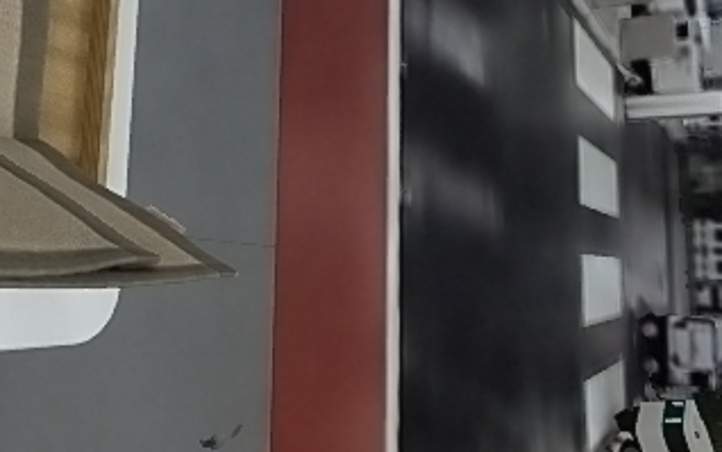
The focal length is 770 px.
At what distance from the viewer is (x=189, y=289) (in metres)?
1.873

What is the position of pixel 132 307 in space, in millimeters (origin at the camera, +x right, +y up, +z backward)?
(-521, -182, -1682)

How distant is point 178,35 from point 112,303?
143.3 cm

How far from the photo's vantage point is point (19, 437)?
4.586ft

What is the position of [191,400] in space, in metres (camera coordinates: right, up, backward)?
(-0.430, -0.420, -1.888)

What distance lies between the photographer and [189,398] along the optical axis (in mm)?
1880

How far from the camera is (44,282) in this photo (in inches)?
9.83

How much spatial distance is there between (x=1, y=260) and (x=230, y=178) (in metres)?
1.818

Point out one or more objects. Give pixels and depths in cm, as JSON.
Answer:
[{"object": "wooden tray wall", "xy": [98, 157], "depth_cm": 46.0}]

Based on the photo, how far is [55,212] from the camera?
30.5 centimetres

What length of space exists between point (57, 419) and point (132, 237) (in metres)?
1.307

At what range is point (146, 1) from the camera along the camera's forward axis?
5.582 ft

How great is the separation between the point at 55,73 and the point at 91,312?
15.8 cm

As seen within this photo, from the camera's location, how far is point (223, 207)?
2.003 metres

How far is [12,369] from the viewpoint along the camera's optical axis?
4.516ft
